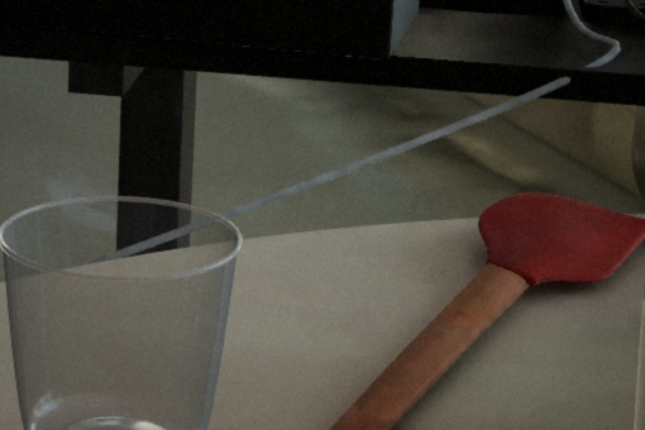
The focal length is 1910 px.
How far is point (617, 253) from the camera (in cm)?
80.1
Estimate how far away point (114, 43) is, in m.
1.165
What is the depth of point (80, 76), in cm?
122.5
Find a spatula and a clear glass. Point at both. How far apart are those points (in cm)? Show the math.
Spatula: at (540, 232), depth ≈ 80.4 cm
Clear glass: at (127, 314), depth ≈ 56.8 cm
Gap in the image plane ≈ 16.1 cm
Depth gap = 80.4 − 56.8 = 23.6 cm
Distance = √(gap in the image plane² + depth gap²) = √(16.1² + 23.6²) = 28.6 cm
